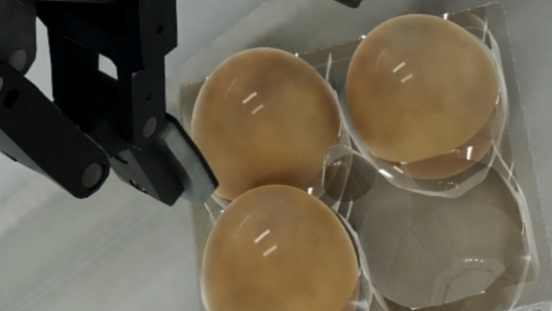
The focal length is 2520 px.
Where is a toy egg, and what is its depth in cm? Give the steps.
Position in the image: (439, 69)
Edges: (404, 15), (438, 154)
Size in pixels = √((438 - 404)² + (154 - 15)²) = 143 px
Actual size ≈ 4.1 cm
Distance from the camera = focal length × actual size / size in pixels = 2520 × 4.1 / 143 = 72.3 cm
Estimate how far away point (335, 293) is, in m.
0.712
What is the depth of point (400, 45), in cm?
71.4
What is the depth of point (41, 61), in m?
0.846
